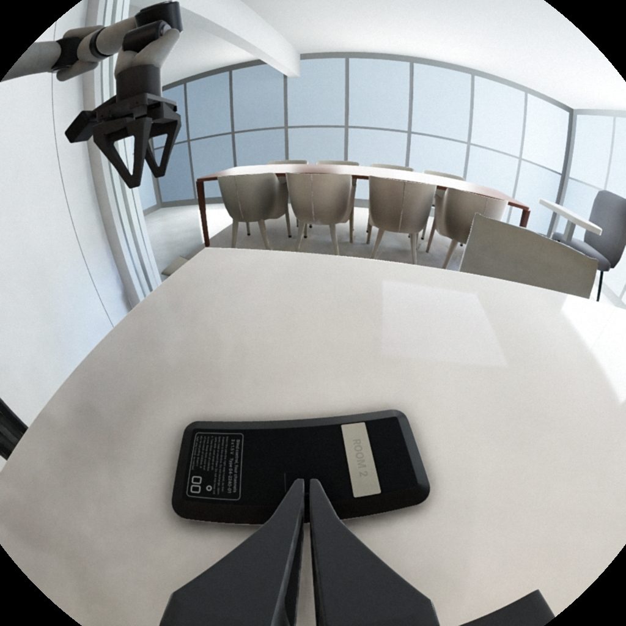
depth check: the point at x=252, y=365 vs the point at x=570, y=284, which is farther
the point at x=570, y=284
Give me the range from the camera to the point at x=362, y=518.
10.0 cm
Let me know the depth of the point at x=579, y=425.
11.7 cm
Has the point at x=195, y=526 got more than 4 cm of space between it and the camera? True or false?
true
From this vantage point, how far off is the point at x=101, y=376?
16.5 cm
